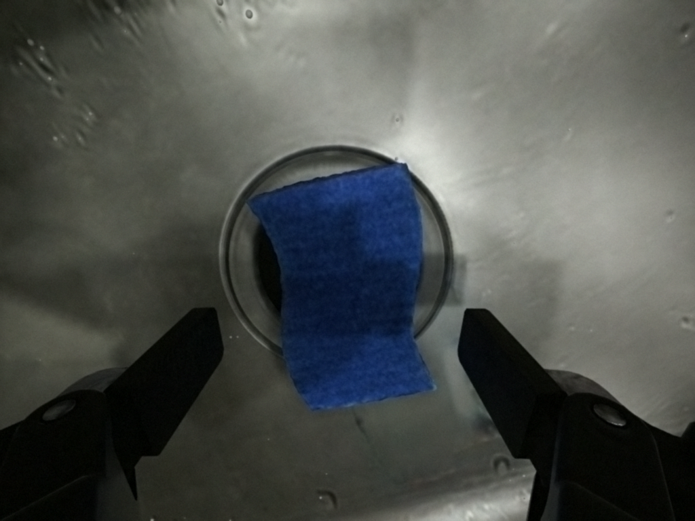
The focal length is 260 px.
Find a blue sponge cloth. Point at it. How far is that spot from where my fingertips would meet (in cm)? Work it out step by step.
Where the fingertips would meet: pixel (340, 311), depth ≈ 10.6 cm
Blue sponge cloth: pixel (323, 263), depth ≈ 11.3 cm
Ahead = object depth - fingertip depth = 11.3 - 10.6 = 0.7 cm
Right of the fingertips ≈ -0.8 cm
Down from the fingertips ≈ -1.9 cm
Distance = √(ahead² + right² + down²) = √(0.7² + (-0.8)² + (-1.9)²) = 2.2 cm
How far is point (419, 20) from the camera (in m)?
0.102
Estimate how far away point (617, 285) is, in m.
0.131
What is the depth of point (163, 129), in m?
0.113
